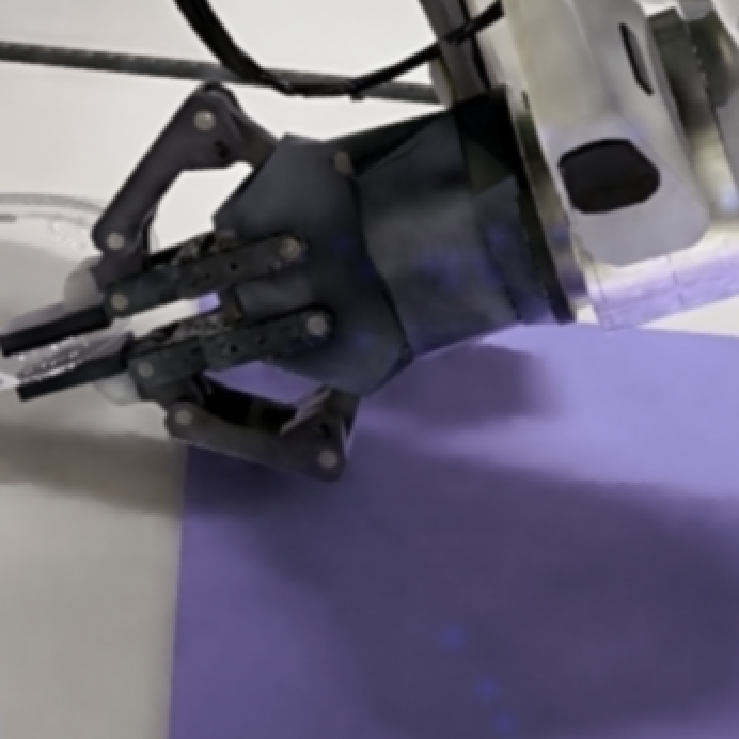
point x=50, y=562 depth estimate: 19.2 inches
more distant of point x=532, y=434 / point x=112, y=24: Point x=112, y=24
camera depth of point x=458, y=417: 22.6 inches
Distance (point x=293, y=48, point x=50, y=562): 15.3 inches
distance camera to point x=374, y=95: 31.2 inches
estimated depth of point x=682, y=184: 16.9 inches
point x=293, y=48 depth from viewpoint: 31.6 inches
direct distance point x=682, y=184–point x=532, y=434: 6.4 inches
